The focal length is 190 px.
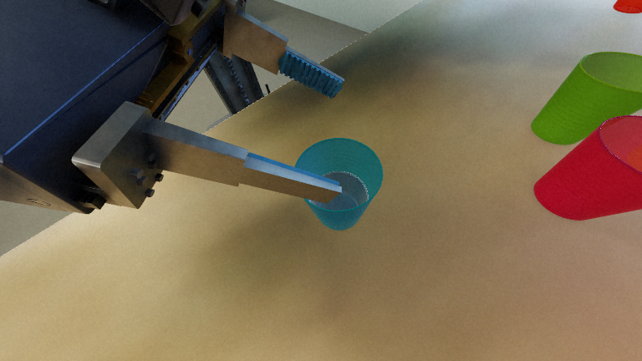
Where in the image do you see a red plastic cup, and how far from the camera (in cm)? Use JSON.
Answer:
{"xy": [583, 191], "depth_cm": 17.0}

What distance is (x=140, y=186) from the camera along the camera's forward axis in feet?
0.255

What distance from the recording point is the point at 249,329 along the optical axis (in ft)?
0.583

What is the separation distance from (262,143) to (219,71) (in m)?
0.484

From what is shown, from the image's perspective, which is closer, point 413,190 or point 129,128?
point 129,128

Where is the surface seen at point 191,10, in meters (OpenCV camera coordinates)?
(-0.052, -0.069, 0.078)

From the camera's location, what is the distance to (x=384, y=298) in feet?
0.592

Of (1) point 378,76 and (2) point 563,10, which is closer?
(1) point 378,76

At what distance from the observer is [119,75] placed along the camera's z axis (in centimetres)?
6.9

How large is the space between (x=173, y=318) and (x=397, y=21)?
27.75 inches

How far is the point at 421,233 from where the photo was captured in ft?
0.684

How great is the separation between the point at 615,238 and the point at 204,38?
1.307ft

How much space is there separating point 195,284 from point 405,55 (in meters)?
0.520

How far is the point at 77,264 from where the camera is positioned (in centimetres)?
22.7

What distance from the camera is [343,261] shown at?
20.1 centimetres

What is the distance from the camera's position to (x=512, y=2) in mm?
486

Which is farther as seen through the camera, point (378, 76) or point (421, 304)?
point (378, 76)

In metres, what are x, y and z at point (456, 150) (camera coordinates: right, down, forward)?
(0.183, -0.040, 0.261)
